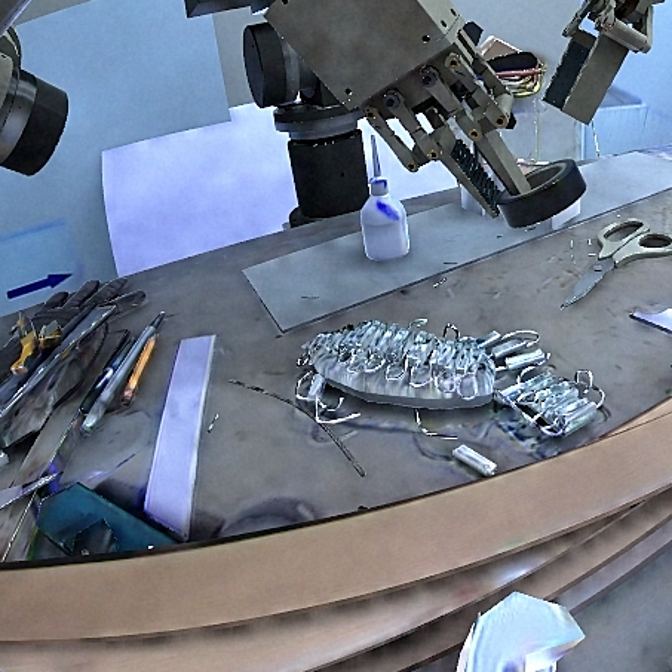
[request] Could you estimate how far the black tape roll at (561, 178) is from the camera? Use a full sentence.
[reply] Measured from the camera, the black tape roll at (561, 178) is 10.9 inches away.
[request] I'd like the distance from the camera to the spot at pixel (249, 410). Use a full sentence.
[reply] The picture puts the spot at pixel (249, 410) at a depth of 13.5 inches.
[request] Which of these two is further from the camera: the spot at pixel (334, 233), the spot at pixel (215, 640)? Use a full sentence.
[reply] Out of the spot at pixel (334, 233) and the spot at pixel (215, 640), the one further from the camera is the spot at pixel (334, 233).
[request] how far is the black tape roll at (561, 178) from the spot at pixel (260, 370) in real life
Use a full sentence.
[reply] Measured point to point, the spot at pixel (260, 370) and the black tape roll at (561, 178) are 9.6 inches apart.
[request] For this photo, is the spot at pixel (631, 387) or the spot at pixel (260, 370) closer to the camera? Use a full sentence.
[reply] Looking at the spot at pixel (631, 387) and the spot at pixel (260, 370), what sits nearer the lens is the spot at pixel (631, 387).
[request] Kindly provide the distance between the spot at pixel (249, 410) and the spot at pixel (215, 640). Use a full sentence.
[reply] Going straight from the spot at pixel (249, 410) to the spot at pixel (215, 640) covers 7.2 inches.
